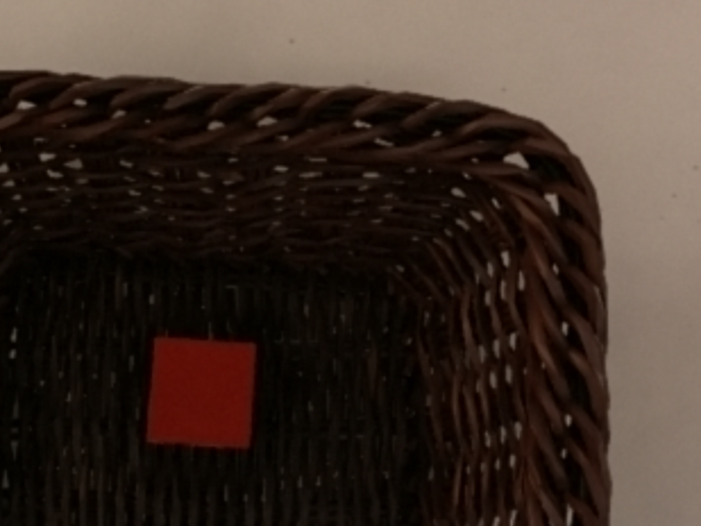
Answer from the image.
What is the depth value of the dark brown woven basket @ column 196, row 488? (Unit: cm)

roughly 21.9 centimetres

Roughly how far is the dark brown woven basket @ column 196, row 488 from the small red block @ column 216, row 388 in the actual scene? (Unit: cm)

roughly 4.1 centimetres

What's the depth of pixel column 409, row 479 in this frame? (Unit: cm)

roughly 24.3 centimetres

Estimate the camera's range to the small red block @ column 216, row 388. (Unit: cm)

roughly 19.9 centimetres

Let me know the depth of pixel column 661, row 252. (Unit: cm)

roughly 28.2 centimetres

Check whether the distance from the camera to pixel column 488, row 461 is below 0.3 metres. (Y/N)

Y

